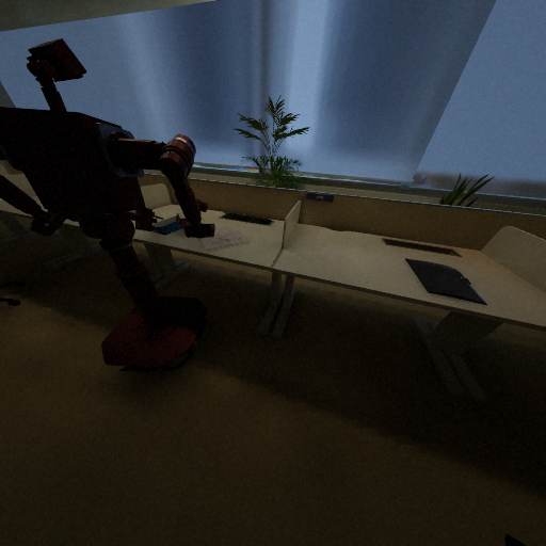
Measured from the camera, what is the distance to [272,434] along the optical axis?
0.913 m

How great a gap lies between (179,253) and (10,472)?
2.066 m

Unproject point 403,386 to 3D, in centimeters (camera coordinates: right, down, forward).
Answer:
(89.6, 77.9, 114.4)

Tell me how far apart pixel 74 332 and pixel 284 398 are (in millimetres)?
1721

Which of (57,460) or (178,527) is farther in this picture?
(57,460)

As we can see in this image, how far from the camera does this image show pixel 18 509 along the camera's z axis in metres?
0.688

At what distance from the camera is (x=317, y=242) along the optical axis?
120.9 cm

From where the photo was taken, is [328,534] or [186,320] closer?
[328,534]

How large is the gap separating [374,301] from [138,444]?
6.983ft

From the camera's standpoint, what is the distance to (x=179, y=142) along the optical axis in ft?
1.976

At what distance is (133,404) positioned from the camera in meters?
0.985

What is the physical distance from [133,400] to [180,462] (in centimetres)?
45.7

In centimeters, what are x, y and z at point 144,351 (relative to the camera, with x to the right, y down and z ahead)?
(-78.4, 47.8, 101.8)

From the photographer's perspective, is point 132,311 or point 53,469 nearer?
point 53,469

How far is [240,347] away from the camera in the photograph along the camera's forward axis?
131.2cm

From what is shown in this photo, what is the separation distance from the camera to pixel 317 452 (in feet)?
2.841

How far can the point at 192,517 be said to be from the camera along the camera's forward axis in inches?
27.31
